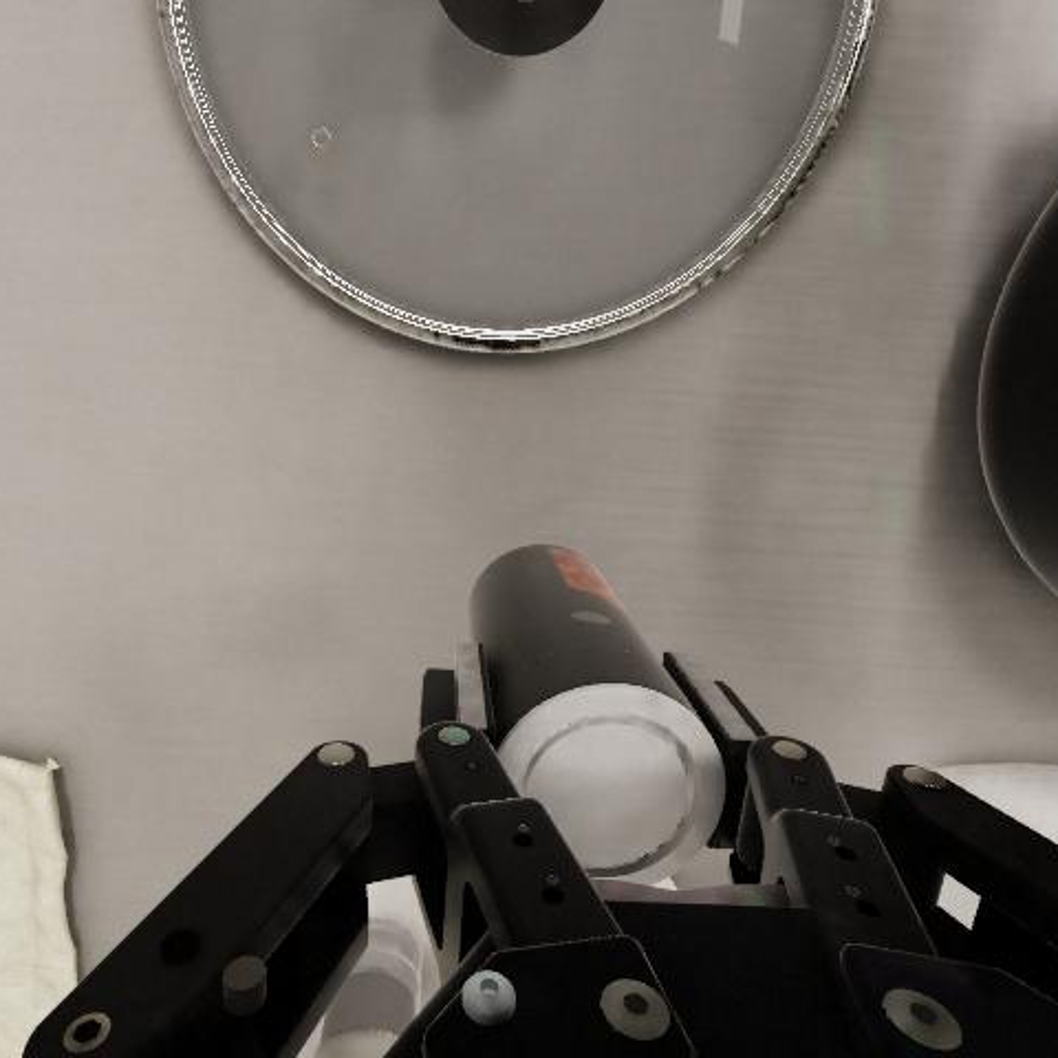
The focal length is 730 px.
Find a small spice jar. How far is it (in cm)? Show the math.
Location: (543, 589)
Edge pixels: (469, 630), (623, 606)
Size in pixels = sqrt((623 - 469)**2 + (630 - 606)**2) = 156 px
Physical size ~ 3.8 cm
Distance = focal length * physical size / size in pixels = 730 * 3.8 / 156 = 17.8 cm
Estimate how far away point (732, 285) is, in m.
0.279
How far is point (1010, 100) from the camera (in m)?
0.261
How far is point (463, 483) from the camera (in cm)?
30.2
